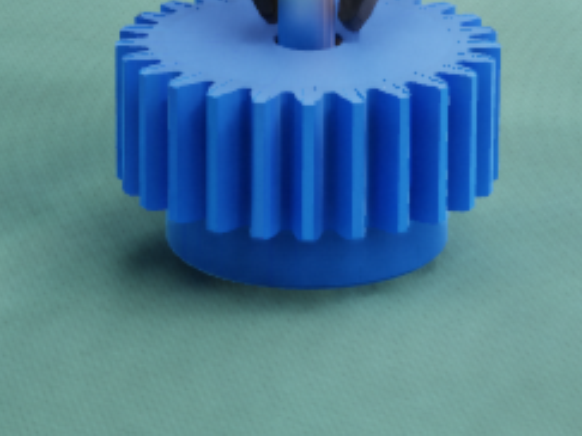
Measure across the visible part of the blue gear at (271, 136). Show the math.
True size ≈ 8.0 cm
Endpoints: (115, 136), (498, 136)
Size in the image = 498 - 115 = 383 px
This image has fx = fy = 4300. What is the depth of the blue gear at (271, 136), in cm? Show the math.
Distance from the camera = focal length · true size / size in the image = 4300 · 8.0 / 383 = 89.8 cm
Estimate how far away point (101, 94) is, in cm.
100.7
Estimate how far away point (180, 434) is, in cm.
81.8
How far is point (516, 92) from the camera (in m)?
1.012
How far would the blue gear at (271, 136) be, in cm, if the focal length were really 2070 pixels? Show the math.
Distance from the camera = focal length · true size / size in the image = 2070 · 8.0 / 383 = 43.2 cm
